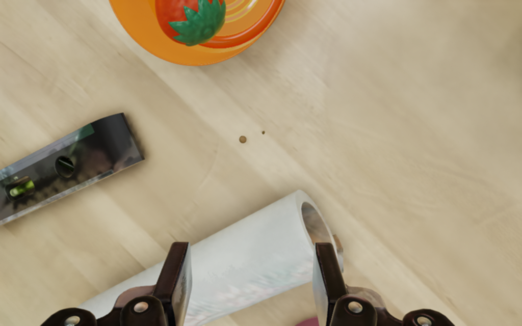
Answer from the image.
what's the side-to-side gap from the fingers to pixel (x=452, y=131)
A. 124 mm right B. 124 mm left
A
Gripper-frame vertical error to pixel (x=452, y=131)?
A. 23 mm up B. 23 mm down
A
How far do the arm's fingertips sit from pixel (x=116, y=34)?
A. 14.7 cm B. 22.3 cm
B
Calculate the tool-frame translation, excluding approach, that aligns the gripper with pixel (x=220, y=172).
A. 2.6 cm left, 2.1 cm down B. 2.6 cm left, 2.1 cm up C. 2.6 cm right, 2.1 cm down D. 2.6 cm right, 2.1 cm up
A
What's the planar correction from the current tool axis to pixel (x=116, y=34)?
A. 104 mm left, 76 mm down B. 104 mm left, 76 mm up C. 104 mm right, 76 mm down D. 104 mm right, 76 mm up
B
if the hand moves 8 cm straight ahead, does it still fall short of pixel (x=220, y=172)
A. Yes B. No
A
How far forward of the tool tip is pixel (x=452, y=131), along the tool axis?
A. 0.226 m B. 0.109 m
B
